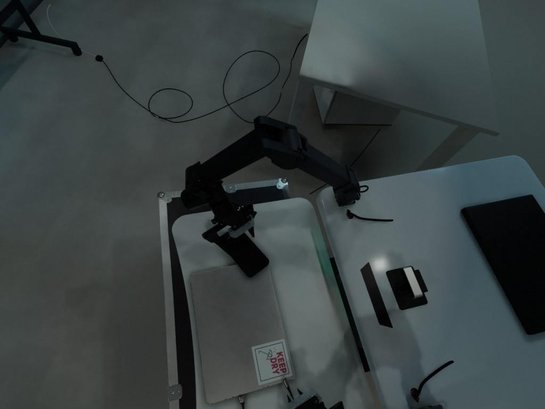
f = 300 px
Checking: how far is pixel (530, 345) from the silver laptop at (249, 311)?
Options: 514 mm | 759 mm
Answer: 759 mm
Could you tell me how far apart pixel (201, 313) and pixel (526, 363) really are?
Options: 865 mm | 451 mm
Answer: 865 mm
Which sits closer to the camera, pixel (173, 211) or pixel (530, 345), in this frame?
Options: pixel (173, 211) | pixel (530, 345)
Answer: pixel (530, 345)
